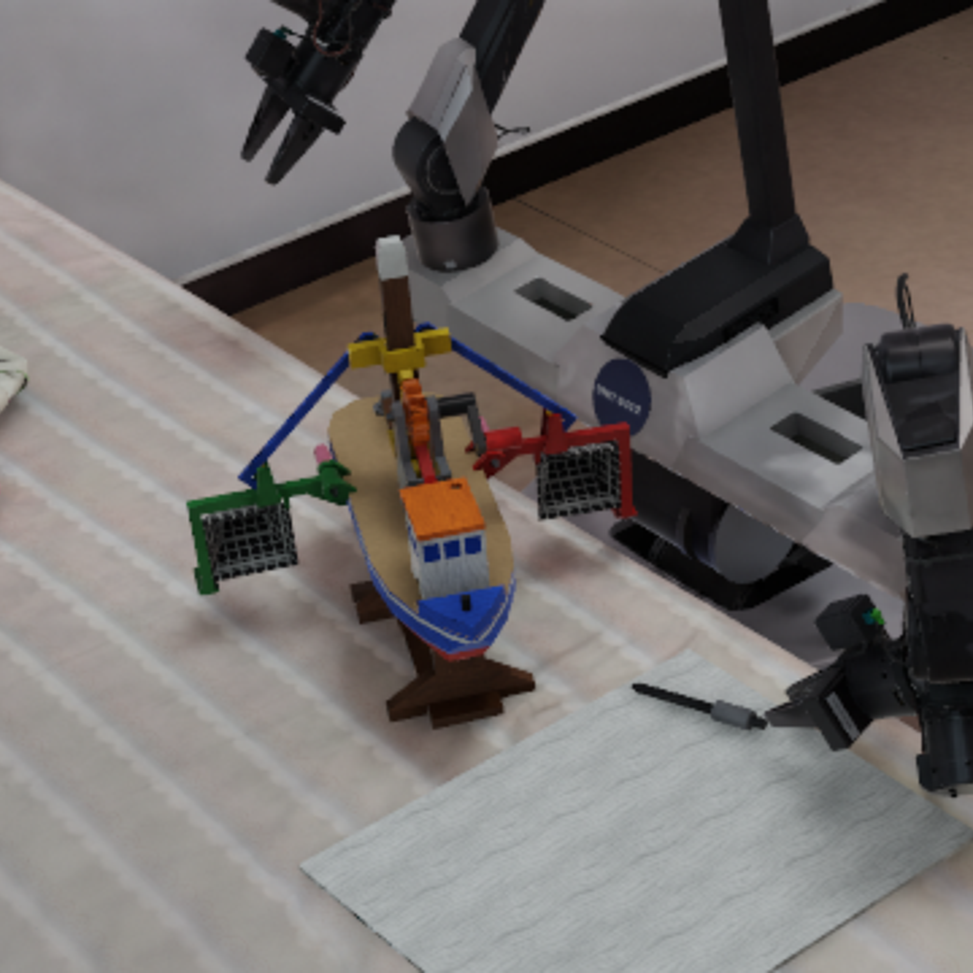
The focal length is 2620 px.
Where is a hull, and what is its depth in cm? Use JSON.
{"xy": [447, 625], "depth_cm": 202.4}
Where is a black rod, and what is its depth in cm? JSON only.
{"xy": [747, 717], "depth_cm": 209.1}
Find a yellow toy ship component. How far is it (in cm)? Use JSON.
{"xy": [439, 341], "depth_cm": 215.1}
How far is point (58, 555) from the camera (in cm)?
239.3
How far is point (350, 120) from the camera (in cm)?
362.5
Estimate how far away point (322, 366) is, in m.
3.474
